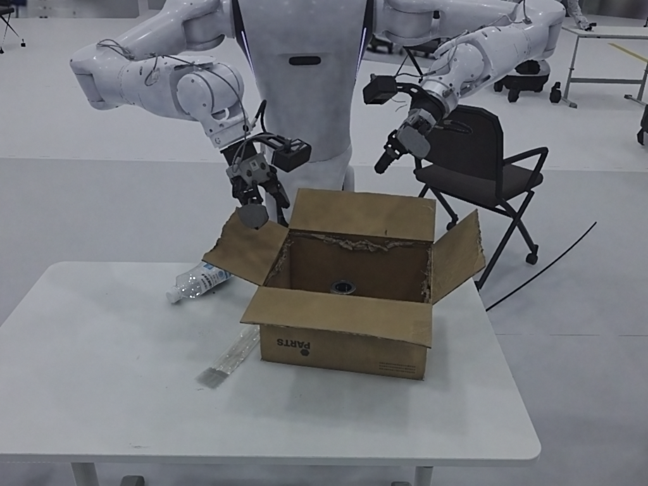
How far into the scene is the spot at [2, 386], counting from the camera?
It's 3.5 ft away.

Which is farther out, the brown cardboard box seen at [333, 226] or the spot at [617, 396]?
The spot at [617, 396], by depth.

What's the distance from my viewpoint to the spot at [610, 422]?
Approximately 6.6 ft.

